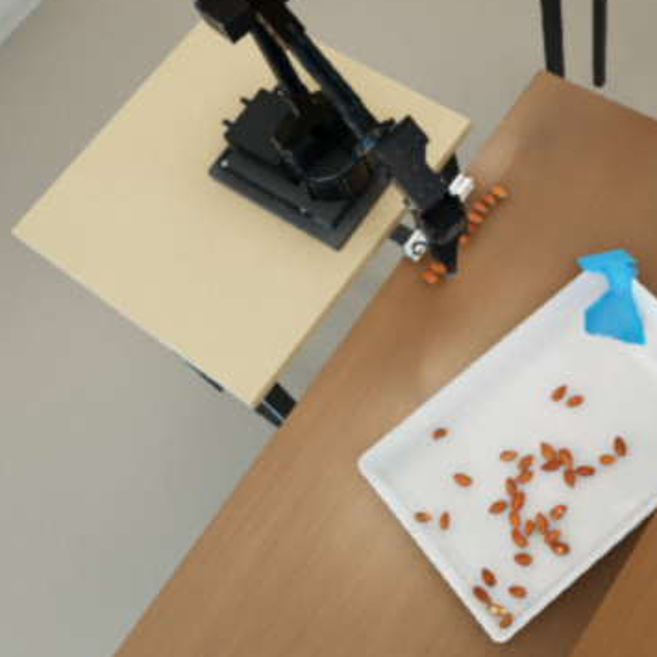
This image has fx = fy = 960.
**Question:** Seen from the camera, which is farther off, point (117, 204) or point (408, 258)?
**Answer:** Point (117, 204).

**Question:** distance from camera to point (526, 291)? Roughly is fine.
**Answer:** About 112 centimeters.

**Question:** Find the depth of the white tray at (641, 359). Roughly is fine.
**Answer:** About 106 centimeters.

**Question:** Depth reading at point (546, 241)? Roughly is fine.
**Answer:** About 114 centimeters.

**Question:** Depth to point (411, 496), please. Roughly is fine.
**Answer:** About 107 centimeters.

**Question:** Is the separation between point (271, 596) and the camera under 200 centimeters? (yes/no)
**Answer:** Yes.

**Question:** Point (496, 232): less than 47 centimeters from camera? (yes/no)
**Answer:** No.

